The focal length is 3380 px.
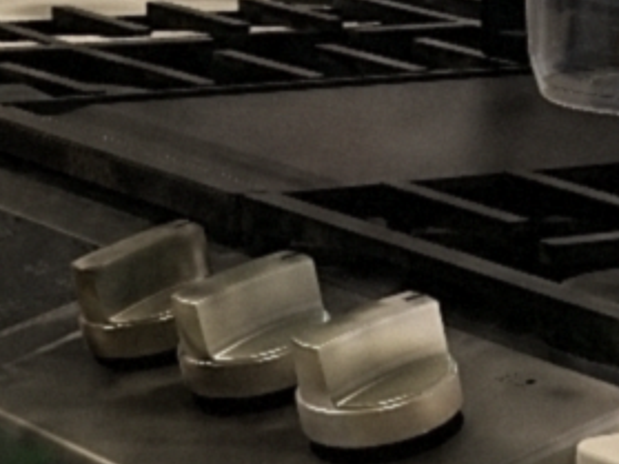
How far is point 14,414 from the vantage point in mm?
1145

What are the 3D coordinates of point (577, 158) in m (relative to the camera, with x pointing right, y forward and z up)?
(0.111, 1.399, 0.030)

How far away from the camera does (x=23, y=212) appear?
1349 millimetres

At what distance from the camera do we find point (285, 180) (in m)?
1.342

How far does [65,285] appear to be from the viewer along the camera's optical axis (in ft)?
4.125

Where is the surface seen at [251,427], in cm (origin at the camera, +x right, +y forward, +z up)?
(-1.9, 109.4, -6.3)

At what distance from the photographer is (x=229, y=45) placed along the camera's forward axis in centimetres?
183.2

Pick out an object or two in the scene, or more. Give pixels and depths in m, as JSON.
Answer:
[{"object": "range knob", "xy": [349, 402], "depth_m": 1.044}]

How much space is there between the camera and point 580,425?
1.045 metres

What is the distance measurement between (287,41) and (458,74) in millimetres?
265

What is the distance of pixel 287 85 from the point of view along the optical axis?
1.552 m

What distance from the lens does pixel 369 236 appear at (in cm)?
120.5
